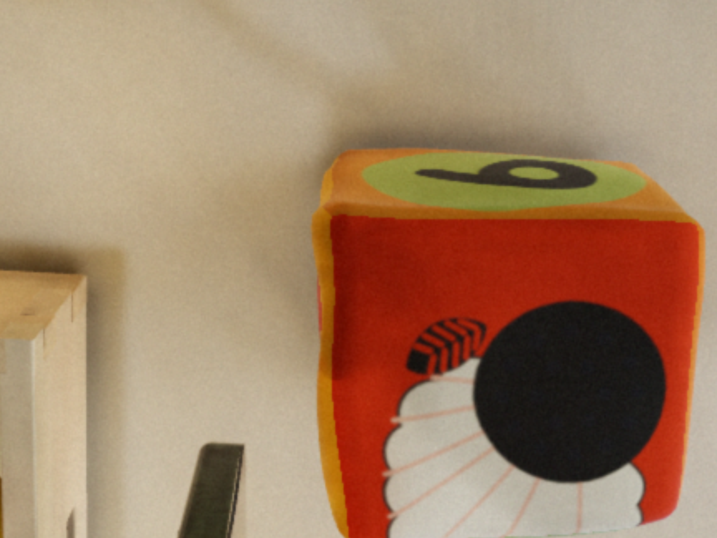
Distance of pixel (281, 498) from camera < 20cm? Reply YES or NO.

NO

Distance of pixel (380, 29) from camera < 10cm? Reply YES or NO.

NO

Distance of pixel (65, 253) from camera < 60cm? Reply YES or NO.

YES

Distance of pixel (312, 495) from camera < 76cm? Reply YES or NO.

YES

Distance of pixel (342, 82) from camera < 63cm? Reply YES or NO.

YES

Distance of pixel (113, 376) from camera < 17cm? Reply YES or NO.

NO

